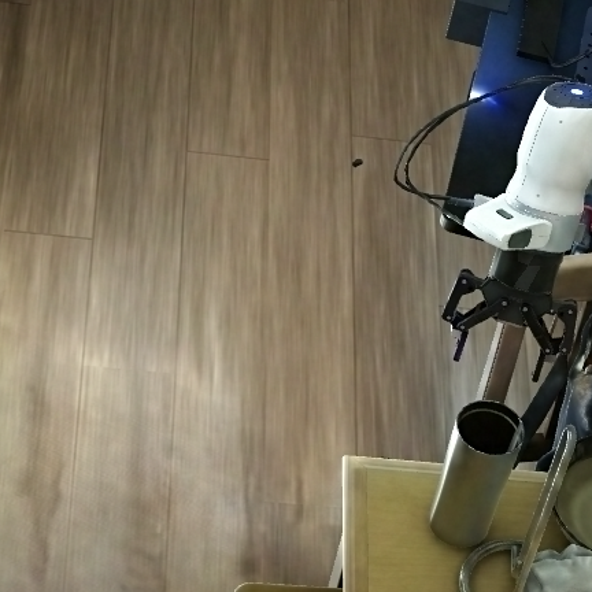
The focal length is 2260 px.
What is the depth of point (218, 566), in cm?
352.8
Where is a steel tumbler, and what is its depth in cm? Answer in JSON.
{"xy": [463, 510], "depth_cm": 263.8}
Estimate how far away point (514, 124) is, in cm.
317.6
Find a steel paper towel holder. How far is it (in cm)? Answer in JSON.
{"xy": [565, 448], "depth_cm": 247.8}
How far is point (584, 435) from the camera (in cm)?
284.5
